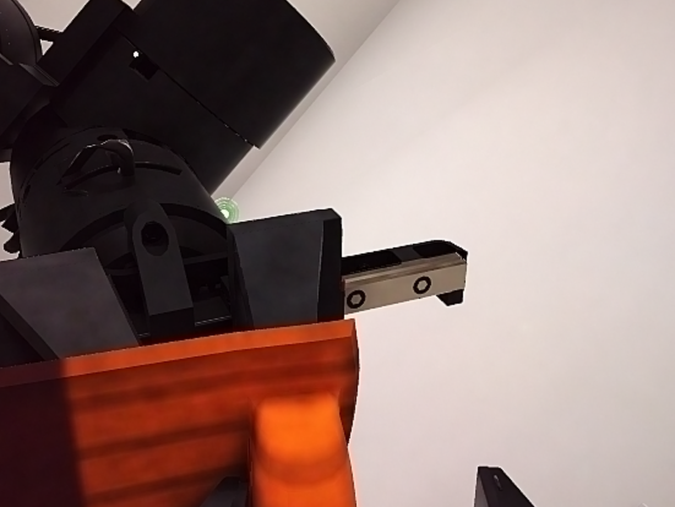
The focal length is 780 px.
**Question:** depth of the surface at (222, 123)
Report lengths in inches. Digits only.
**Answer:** 9.8

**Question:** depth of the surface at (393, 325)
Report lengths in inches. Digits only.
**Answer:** 41.3

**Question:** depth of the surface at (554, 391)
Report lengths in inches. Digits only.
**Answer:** 32.6

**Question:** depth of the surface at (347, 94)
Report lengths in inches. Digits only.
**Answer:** 57.7

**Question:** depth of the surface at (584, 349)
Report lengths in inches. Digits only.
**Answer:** 32.6

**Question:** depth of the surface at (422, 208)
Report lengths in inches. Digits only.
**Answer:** 44.8

